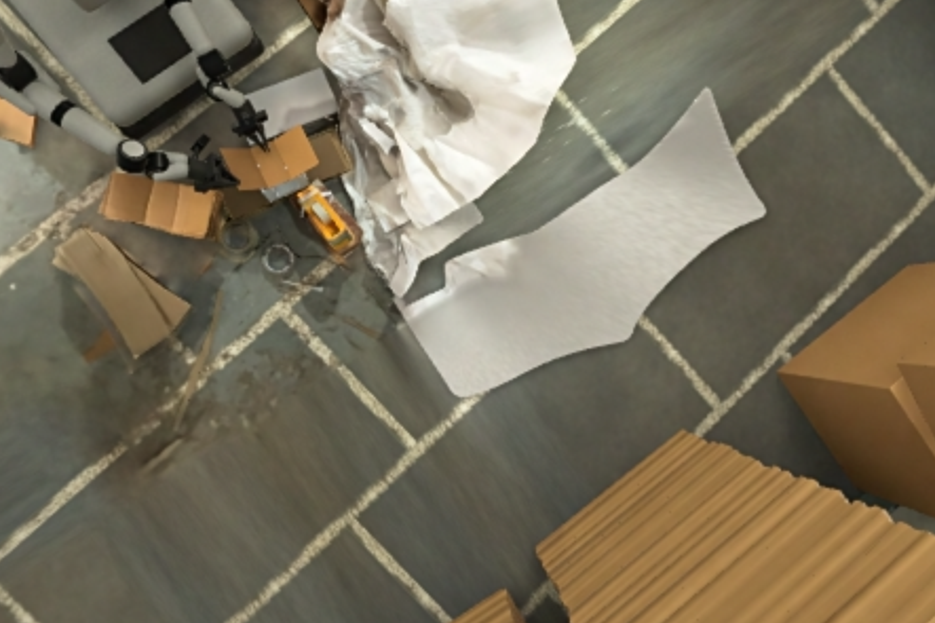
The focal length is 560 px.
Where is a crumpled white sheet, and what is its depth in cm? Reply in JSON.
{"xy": [473, 77], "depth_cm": 151.5}
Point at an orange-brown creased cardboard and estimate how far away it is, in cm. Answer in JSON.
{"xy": [256, 172], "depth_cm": 159.7}
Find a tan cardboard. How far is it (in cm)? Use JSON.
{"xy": [104, 279], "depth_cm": 166.4}
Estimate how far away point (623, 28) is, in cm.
195.1
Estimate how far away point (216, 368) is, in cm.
174.1
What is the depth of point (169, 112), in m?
1.654
